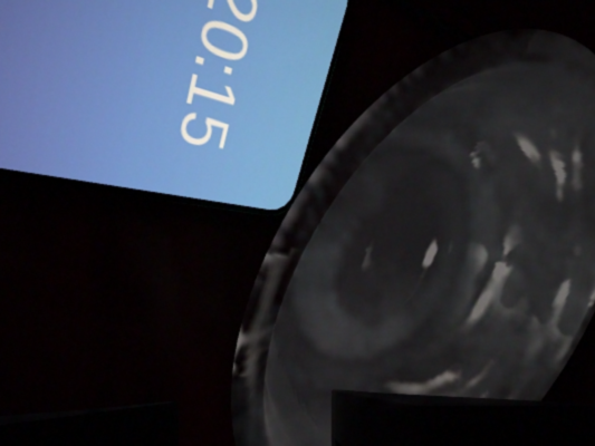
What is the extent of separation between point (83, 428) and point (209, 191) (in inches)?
2.69

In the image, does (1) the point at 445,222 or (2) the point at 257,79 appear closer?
(2) the point at 257,79

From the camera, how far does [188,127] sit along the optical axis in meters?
0.11

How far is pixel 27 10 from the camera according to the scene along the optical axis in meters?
0.09

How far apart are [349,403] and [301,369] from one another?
0.10m

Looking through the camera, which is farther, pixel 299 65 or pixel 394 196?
pixel 394 196

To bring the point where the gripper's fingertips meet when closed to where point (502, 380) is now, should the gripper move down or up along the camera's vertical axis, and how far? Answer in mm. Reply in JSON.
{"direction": "down", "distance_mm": 24}

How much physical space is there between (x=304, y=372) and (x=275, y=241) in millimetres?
98

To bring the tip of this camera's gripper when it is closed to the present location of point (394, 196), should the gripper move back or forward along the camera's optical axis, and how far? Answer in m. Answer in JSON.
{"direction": "forward", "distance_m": 0.058}

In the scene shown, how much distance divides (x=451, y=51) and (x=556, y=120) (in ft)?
0.26

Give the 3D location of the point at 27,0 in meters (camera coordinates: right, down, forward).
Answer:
(-0.055, -0.046, 0.086)

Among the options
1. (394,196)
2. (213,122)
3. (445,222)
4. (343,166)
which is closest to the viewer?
(343,166)

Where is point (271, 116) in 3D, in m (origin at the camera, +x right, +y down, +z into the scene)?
(-0.007, -0.031, 0.120)

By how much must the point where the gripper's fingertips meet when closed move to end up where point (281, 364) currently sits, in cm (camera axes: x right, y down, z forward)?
(0.5, 0.2, 5.0)

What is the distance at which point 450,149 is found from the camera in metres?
0.17

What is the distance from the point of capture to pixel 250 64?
0.369ft

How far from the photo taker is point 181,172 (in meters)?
0.11

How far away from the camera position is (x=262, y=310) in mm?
92

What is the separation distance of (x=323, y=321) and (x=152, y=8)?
124mm

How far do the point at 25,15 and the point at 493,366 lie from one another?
21.7 cm

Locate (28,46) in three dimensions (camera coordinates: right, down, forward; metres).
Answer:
(-0.057, -0.037, 0.089)

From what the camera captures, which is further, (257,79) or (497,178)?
(497,178)

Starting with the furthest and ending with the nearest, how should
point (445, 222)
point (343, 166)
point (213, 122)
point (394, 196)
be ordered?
point (445, 222), point (394, 196), point (213, 122), point (343, 166)

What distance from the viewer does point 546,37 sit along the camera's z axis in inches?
4.24

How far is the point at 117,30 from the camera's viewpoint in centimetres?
9.5

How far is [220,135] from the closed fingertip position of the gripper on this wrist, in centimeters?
7.6

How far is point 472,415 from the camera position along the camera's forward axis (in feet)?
0.11
